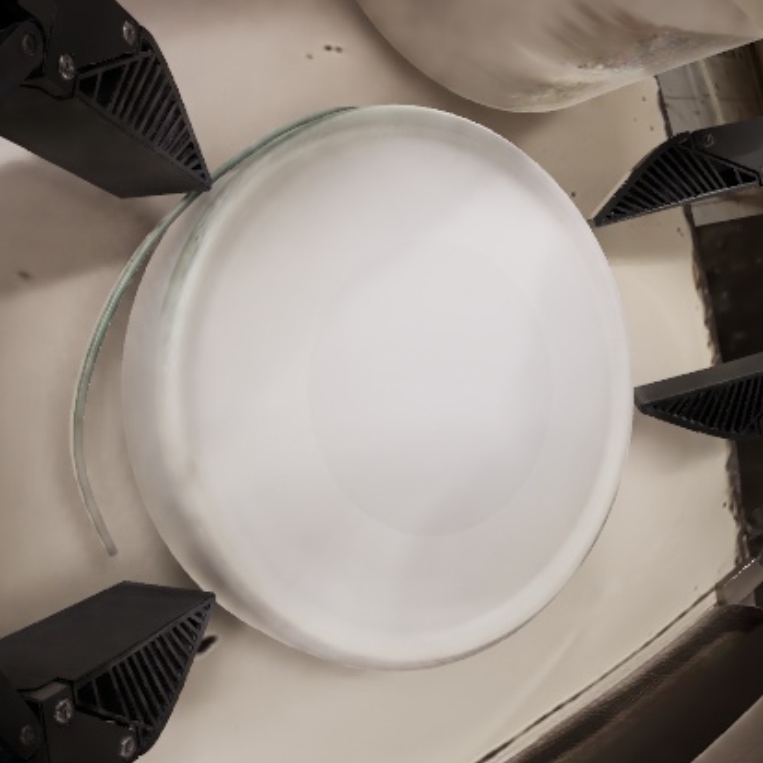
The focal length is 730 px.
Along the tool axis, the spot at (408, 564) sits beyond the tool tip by 10mm.
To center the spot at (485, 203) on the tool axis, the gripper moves 78mm right and 57mm up.
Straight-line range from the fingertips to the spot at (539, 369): 103mm.
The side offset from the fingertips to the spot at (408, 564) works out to 57mm right.
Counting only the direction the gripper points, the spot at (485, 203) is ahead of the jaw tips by 28mm.
